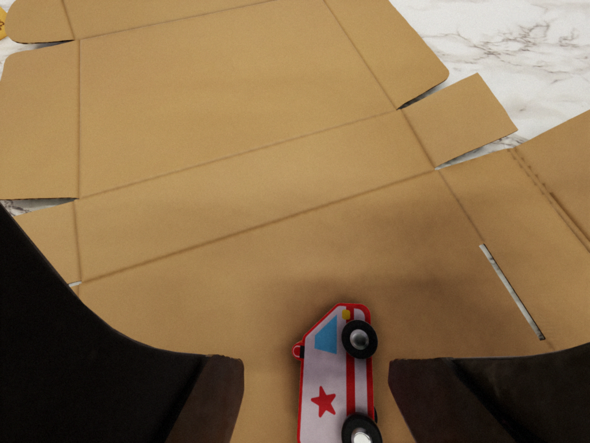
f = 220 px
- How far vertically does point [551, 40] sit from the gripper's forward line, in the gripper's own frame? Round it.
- Move 21 centimeters up.
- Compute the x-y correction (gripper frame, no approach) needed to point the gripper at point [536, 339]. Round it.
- The alignment correction needed for point [536, 339] in the gripper's own frame is 13 centimeters to the right and 2 centimeters down.
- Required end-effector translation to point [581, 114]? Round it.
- Move 19 centimeters to the right, 12 centimeters up and 8 centimeters forward.
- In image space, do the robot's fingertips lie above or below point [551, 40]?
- The robot's fingertips appear below point [551, 40] in the photo.
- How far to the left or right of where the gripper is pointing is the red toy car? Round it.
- Just about 1 centimeter to the right.
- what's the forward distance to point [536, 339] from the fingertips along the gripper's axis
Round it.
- About 3 centimeters, forward only.
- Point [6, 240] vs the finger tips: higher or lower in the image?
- In the image, point [6, 240] appears higher than the finger tips.
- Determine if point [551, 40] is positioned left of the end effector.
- no
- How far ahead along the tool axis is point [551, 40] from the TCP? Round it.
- Point [551, 40]: 16 centimeters.
